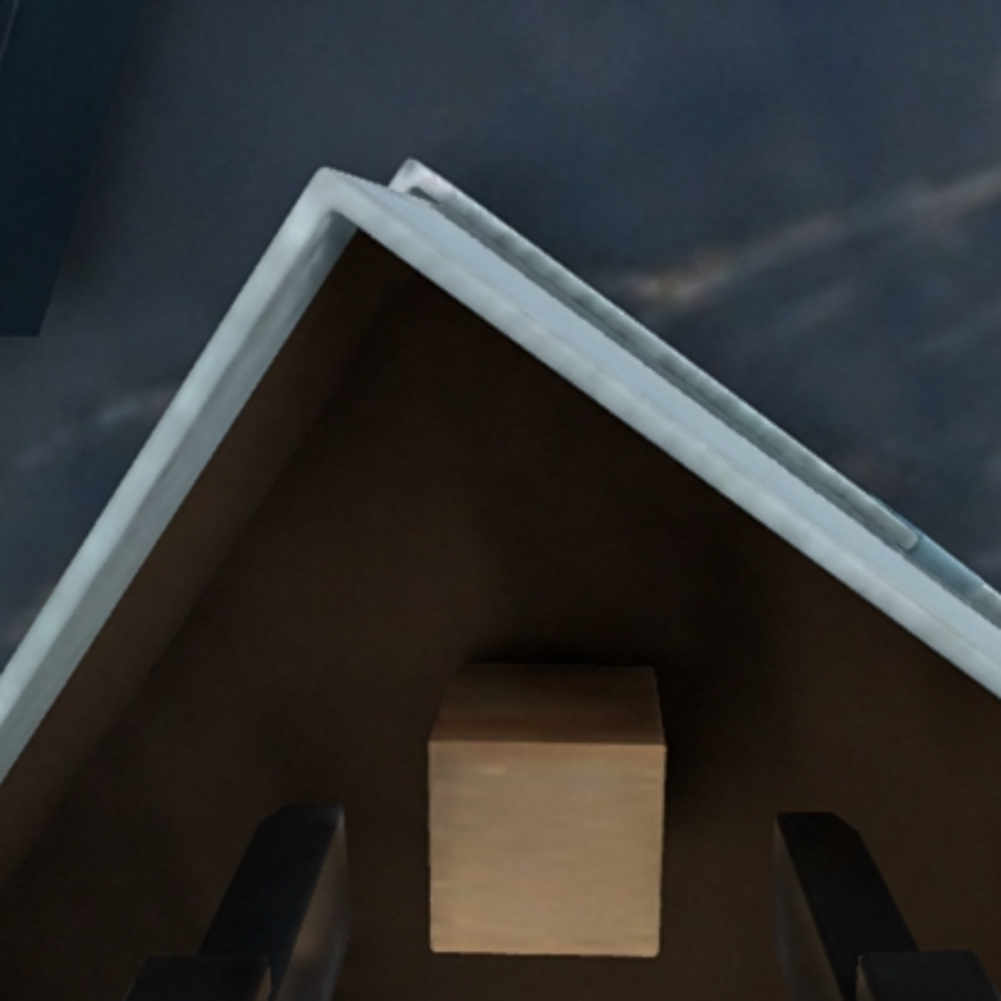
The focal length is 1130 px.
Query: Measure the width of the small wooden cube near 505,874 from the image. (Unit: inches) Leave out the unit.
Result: 1.2
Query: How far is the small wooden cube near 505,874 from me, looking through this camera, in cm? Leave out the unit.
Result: 14.3
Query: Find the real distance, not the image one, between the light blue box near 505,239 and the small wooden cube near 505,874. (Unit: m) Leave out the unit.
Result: 0.078
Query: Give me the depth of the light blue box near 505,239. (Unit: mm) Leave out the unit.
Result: 131
